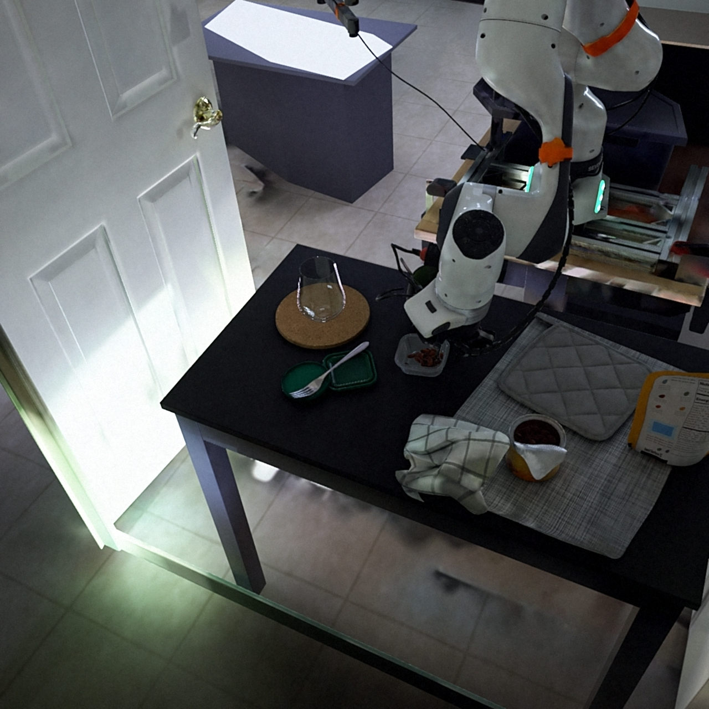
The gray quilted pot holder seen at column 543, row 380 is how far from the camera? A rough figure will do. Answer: Roughly 1.23 m from the viewpoint.
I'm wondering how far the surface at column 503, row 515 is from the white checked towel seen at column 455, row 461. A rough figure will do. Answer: My estimate is 0.11 m.
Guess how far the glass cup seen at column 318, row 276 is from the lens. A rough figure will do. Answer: About 1.37 m.
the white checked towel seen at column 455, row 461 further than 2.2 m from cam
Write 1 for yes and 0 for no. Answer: 0
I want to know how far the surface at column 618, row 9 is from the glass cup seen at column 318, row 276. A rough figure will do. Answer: I'd say 0.68 m.
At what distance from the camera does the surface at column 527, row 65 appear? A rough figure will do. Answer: I'd estimate 0.94 m.
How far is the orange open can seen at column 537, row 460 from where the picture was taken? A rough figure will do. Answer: It's roughly 1.05 m from the lens.
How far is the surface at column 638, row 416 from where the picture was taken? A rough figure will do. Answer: Maybe 1.07 m.
